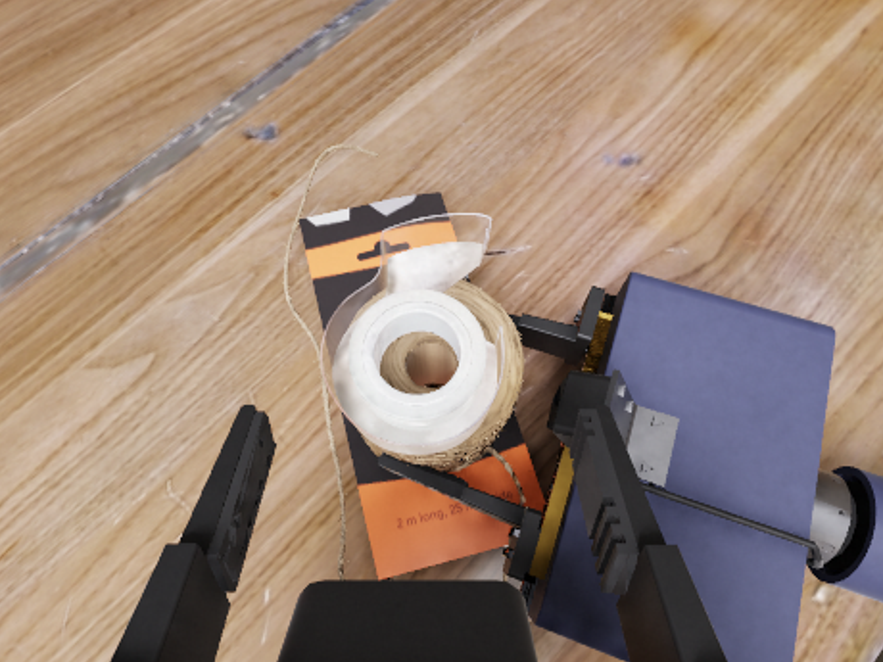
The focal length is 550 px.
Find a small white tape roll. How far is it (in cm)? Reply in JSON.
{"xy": [390, 425], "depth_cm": 18.6}
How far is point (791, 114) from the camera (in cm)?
36.5
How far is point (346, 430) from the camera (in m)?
0.293
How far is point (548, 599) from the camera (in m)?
0.194
